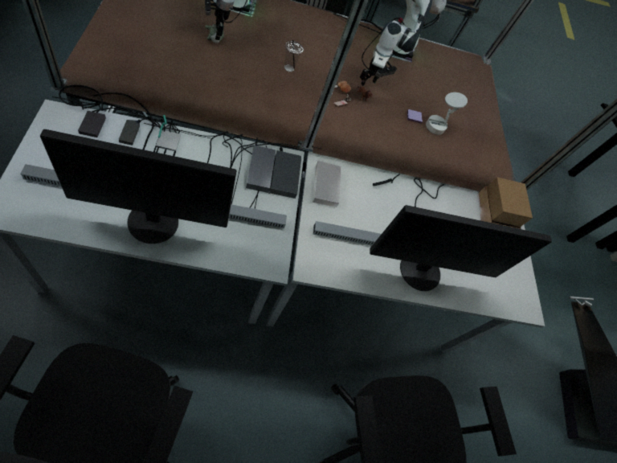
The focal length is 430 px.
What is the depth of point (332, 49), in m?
2.595
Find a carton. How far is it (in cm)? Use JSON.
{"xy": [513, 194], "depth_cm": 213.7}
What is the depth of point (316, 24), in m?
2.675
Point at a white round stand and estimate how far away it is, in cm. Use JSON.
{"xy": [435, 127], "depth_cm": 242.1}
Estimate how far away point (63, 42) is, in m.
3.073
